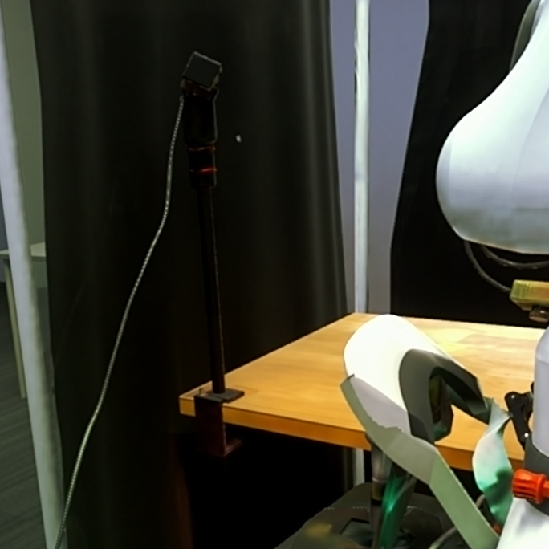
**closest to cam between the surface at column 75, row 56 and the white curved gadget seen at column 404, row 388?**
white curved gadget seen at column 404, row 388

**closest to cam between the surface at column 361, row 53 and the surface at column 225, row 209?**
surface at column 225, row 209

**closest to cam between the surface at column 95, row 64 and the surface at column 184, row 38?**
surface at column 95, row 64

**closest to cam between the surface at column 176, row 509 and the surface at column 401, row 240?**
surface at column 176, row 509

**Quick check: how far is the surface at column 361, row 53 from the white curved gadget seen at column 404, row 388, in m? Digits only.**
1.39

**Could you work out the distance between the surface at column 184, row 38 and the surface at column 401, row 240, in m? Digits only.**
0.86

